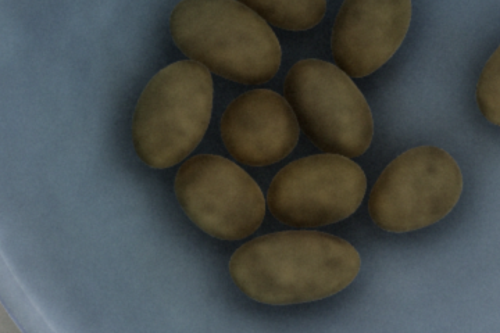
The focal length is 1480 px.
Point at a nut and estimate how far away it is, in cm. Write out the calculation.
Location: (246, 47)
Edges: (175, 5), (277, 69)
Size in the image = sqrt((277 - 175)**2 + (69 - 5)**2) = 120 px
True size ~ 2.1 cm
Depth = focal length * true size / size in the image = 1480 * 2.1 / 120 = 25.9 cm
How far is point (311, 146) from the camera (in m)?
0.267
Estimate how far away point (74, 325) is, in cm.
21.1
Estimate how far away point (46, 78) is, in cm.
24.0
